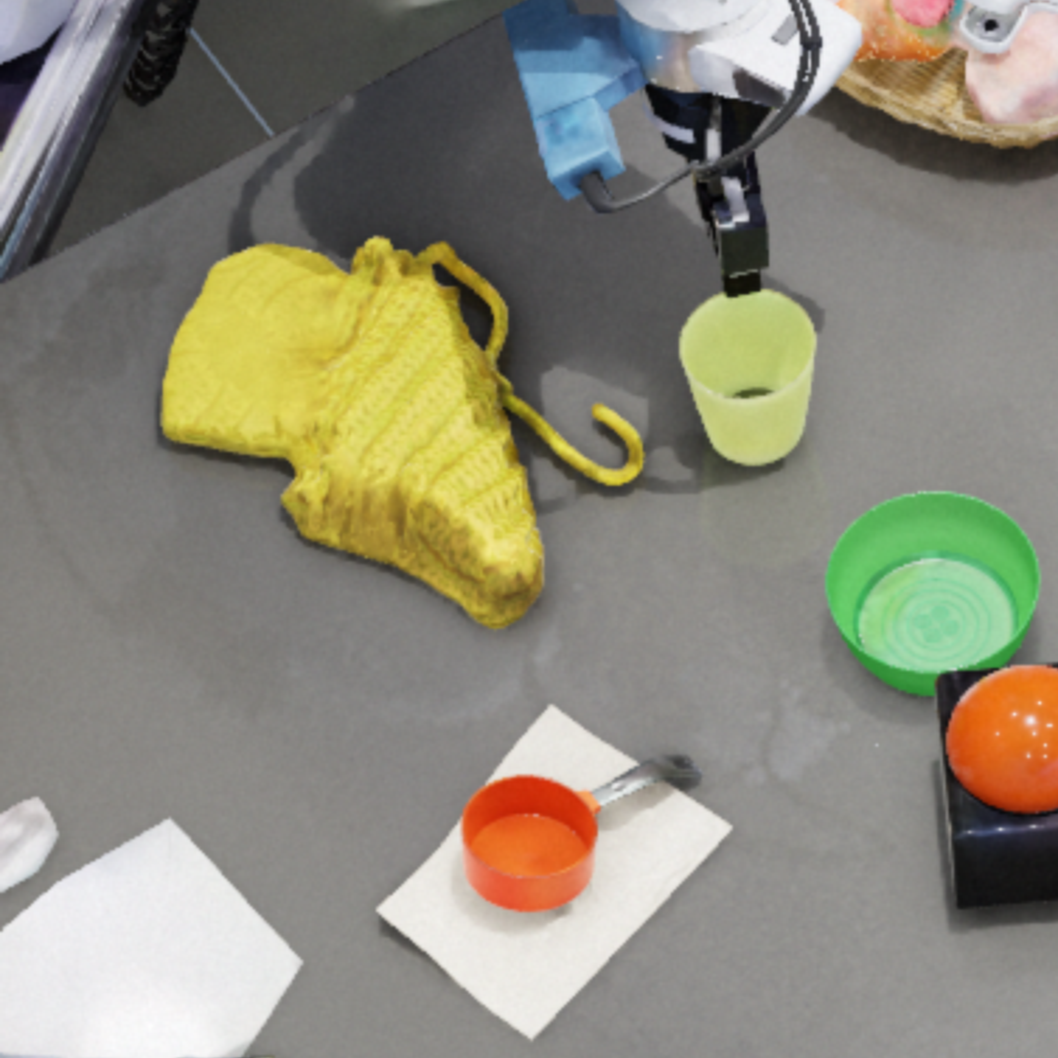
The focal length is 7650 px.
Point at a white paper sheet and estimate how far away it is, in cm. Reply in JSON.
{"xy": [71, 978], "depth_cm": 417.3}
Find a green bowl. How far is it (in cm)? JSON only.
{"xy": [961, 562], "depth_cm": 430.6}
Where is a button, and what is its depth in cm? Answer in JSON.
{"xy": [1006, 739], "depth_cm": 410.8}
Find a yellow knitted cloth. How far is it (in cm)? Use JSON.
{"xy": [422, 475], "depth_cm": 428.9}
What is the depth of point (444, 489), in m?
4.282
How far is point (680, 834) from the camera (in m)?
4.213
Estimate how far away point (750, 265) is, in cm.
421.9
